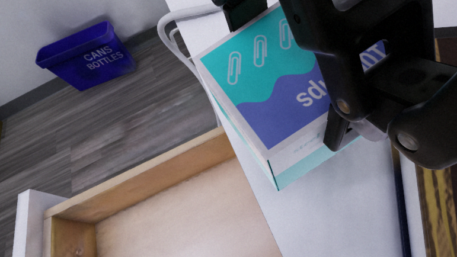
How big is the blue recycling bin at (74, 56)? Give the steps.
True size ~ 47.9 cm
Edge pixels: (53, 73), (123, 44)
Apparent size = sqrt((123 - 53)**2 + (73 - 44)**2) = 76 px
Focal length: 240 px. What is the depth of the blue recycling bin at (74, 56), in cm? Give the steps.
Depth = focal length * true size / apparent size = 240 * 47.9 / 76 = 151.3 cm
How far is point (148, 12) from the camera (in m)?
1.541
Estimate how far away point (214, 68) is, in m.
0.119
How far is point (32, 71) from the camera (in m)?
1.585
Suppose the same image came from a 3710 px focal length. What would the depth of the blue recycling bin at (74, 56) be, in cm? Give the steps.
Depth = focal length * true size / apparent size = 3710 * 47.9 / 76 = 2338.3 cm
